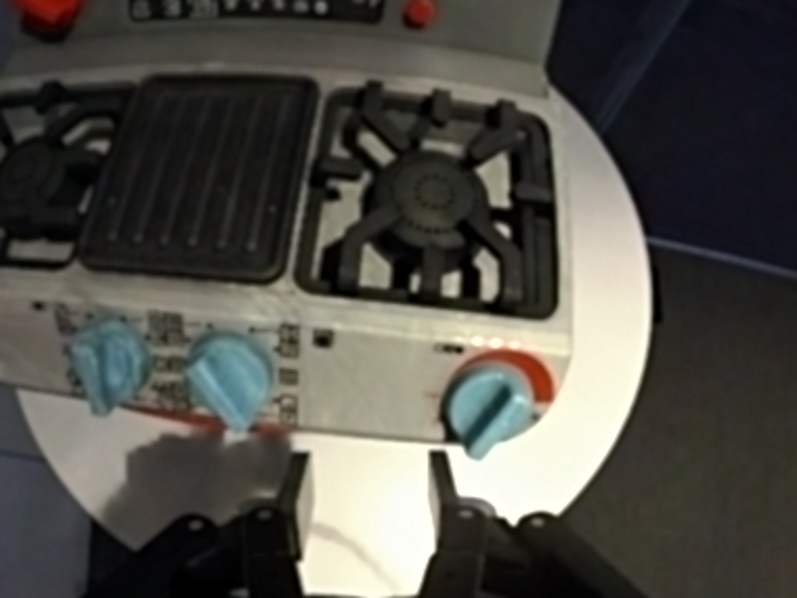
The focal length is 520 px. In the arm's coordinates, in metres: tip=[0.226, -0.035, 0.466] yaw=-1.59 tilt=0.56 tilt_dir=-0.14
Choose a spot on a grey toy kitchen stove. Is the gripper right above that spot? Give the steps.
Grey toy kitchen stove: pixel (309, 124)
Where the gripper would land: (350, 482)
Offset right in the image ~ -0.030 m
Offset up in the image ~ 0.162 m
Image right, in the arm's axes = (cos(yaw), sin(yaw)) = (cos(-1.59), sin(-1.59)) = (-0.019, -1.000)
Image up, in the arm's axes = (-sin(yaw), cos(yaw)) = (1.000, -0.019)
Move = offset right * image right + offset up * image up = -0.030 * (-0.019, -1.000) + 0.162 * (1.000, -0.019) = (0.163, 0.027) m
Target = tip + move = (0.226, -0.035) + (0.163, 0.027) = (0.389, -0.008) m
Distance to move = sqrt(0.163**2 + 0.027**2) = 0.165 m
Lined up (within 0.02 m)? 0.165 >= 0.02, so no
